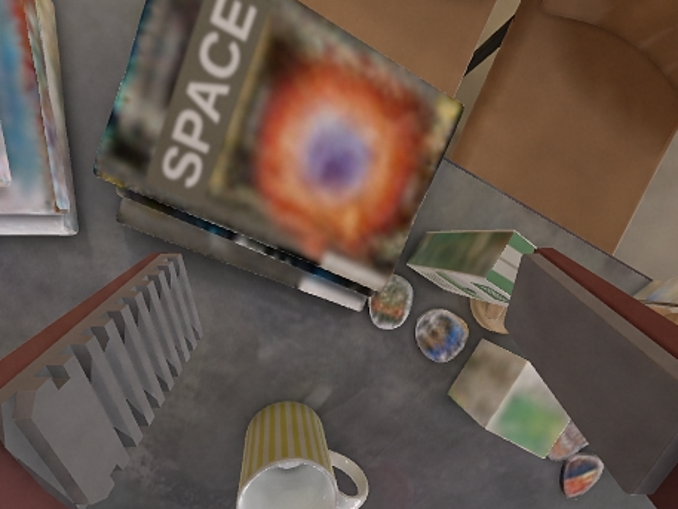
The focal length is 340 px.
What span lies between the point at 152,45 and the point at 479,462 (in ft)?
1.638

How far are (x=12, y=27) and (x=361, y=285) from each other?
288 millimetres

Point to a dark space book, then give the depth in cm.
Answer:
(350,137), 28.1 cm

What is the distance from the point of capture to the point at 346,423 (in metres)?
0.339

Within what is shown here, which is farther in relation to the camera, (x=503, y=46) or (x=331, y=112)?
(x=503, y=46)

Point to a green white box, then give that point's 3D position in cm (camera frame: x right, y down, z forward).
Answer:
(479, 385), at (14.4, 13.8, 32.4)

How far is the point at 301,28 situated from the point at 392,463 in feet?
1.349

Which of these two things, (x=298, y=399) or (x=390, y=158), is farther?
(x=298, y=399)

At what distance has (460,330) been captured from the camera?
35.1 centimetres

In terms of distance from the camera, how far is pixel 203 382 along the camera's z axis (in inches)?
12.30

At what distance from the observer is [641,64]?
0.735 meters

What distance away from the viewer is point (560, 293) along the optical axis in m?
0.057

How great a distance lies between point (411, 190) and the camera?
0.952 feet

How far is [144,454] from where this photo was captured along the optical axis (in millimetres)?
304

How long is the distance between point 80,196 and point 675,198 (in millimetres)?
1079

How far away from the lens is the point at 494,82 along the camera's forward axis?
0.692m

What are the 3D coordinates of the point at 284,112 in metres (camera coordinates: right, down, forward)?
(-0.039, -0.096, 0.272)

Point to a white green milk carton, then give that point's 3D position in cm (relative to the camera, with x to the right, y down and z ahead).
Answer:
(487, 264), at (9.8, 1.2, 22.3)

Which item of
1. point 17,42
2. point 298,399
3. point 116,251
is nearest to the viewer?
point 17,42

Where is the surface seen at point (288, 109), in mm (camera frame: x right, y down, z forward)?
(-35, -99, 272)

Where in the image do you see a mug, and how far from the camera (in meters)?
(285,497), 0.283 meters
